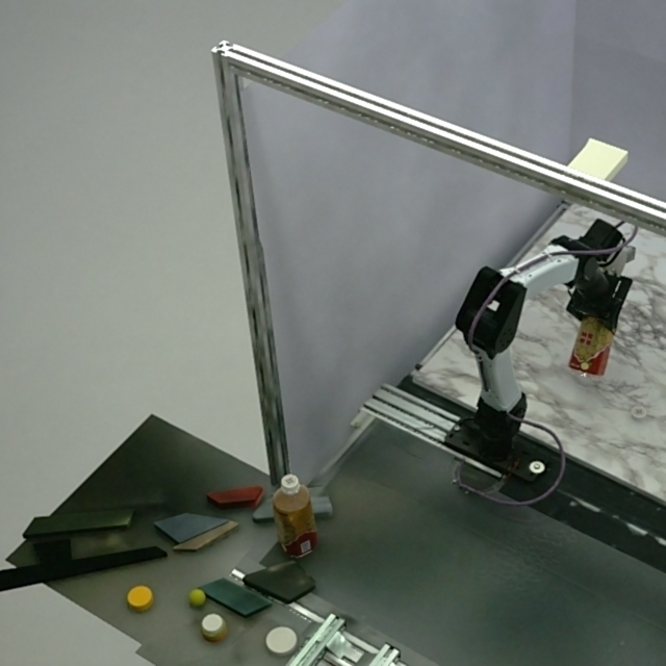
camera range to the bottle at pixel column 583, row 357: 3.0 meters
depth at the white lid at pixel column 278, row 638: 2.7 meters
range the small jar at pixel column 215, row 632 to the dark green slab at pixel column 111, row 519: 0.3 meters
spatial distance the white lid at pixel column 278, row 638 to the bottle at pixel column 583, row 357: 0.8 meters
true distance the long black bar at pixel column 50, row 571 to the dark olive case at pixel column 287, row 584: 0.4 meters
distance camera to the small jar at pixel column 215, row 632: 2.7 meters
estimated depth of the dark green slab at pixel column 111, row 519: 2.9 meters
